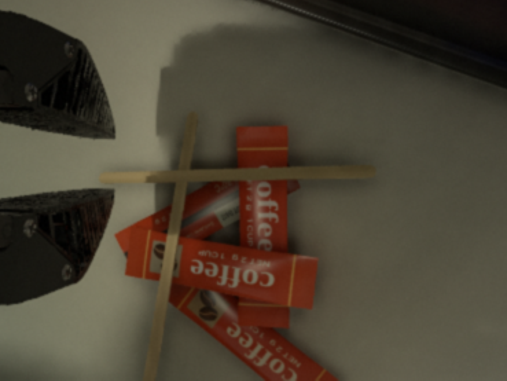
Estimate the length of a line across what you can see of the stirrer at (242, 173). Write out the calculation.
True size ≈ 13.9 cm
Opposite edges: (99, 177), (376, 171)
Apparent size = sqrt((376 - 99)^2 + (177 - 171)^2) = 277 px
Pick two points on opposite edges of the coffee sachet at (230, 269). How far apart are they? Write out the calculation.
True size ≈ 6.9 cm
Opposite edges: (174, 260), (314, 283)
Apparent size = sqrt((314 - 174)^2 + (283 - 260)^2) = 142 px
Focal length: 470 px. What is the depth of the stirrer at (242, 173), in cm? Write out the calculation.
Distance from the camera = focal length * true size / apparent size = 470 * 13.9 / 277 = 23.6 cm
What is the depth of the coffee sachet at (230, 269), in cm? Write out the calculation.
Distance from the camera = focal length * true size / apparent size = 470 * 6.9 / 142 = 22.8 cm
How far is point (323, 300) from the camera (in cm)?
23.2
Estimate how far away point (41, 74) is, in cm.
12.9
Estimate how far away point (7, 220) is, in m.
0.117
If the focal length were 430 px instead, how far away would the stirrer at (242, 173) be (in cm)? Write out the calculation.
Distance from the camera = focal length * true size / apparent size = 430 * 13.9 / 277 = 21.6 cm
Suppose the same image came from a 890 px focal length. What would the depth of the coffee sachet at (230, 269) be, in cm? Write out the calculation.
Distance from the camera = focal length * true size / apparent size = 890 * 6.9 / 142 = 43.2 cm
